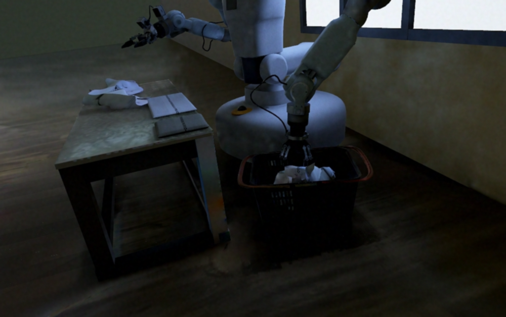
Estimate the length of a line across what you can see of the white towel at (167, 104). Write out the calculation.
Real span ≈ 14.4 cm
Opposite edges: (149, 108), (189, 100)
Span in the image = √((189 − 149)² + (108 − 100)²) = 41 px
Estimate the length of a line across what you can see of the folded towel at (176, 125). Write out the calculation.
Real span ≈ 14.3 cm
Opposite edges: (155, 130), (205, 120)
Span in the image = √((205 − 155)² + (130 − 120)²) = 51 px
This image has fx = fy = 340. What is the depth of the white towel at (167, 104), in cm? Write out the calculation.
Distance from the camera = focal length × real span / span in the image = 340 × 14.4 / 41 = 119.4 cm
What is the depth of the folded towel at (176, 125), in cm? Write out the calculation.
Distance from the camera = focal length × real span / span in the image = 340 × 14.3 / 51 = 95.3 cm
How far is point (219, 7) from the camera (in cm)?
152.7
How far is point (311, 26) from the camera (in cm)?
203.6
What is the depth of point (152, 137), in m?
0.949
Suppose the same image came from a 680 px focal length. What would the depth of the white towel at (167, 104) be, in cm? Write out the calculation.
Distance from the camera = focal length × real span / span in the image = 680 × 14.4 / 41 = 238.8 cm
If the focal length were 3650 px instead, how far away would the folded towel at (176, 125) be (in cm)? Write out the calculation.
Distance from the camera = focal length × real span / span in the image = 3650 × 14.3 / 51 = 1023.4 cm
